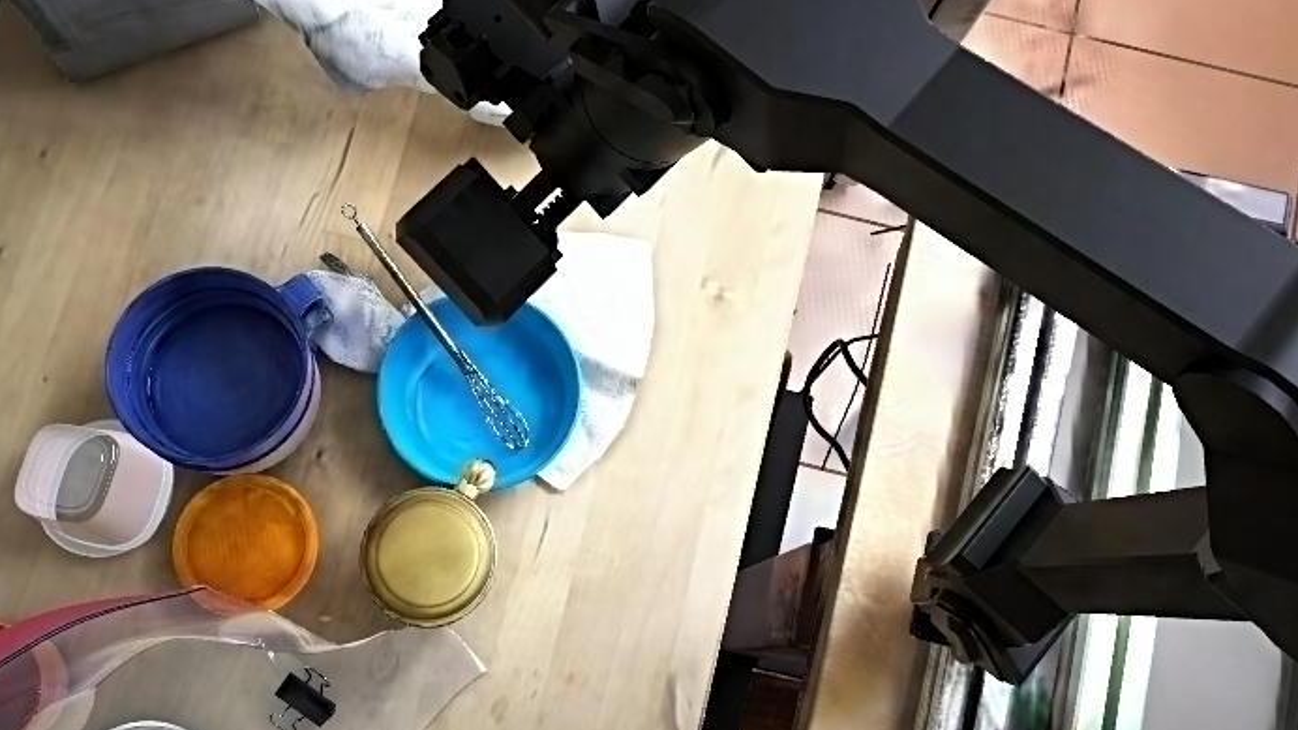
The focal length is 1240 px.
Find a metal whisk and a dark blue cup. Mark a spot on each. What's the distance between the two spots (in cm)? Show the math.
Metal whisk: at (419, 304), depth ≈ 70.4 cm
Dark blue cup: at (227, 363), depth ≈ 71.0 cm
Offset across the image ≈ 11.5 cm
Depth offset = 71.0 - 70.4 = 0.6 cm
Distance = sqrt(offset across the image^2 + depth offset^2) = sqrt(11.5^2 + 0.6^2) = 11.5 cm
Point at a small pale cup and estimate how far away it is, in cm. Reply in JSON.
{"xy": [115, 505], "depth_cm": 66.2}
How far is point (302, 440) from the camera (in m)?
0.74
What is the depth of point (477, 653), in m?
0.71
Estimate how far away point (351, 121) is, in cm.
77.9
